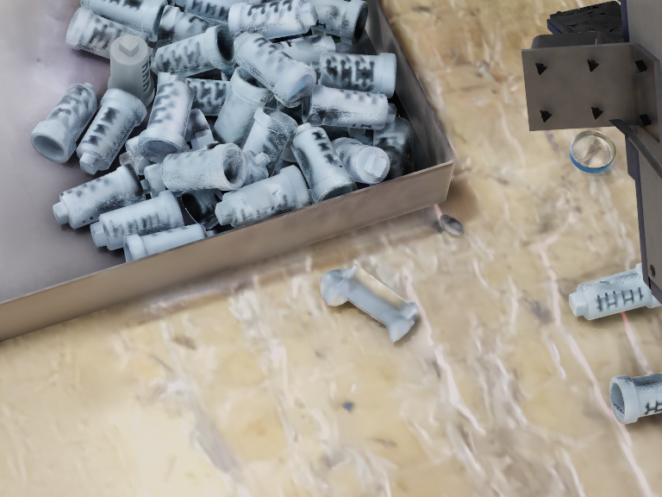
What's the distance to the spot at 593,167 from the camera position? No need to be exact.
~89 cm.

Let me know the depth of the spot at 59,235. No need to be exact.
~87 cm.

How far away does the spot at 24,215 sit from the point where this was shot? No need to be exact.
~87 cm.

distance camera the spot at 444,196
No need to be exact.
~88 cm.

does the spot at 365,186 sit further than 160 cm away from the lens
Answer yes or no.
No.

Find the depth of the spot at 286,14. No need to be exact.
~88 cm.

How far is the spot at 288,205 from where the picture was taken? No need to be exact.
~85 cm.

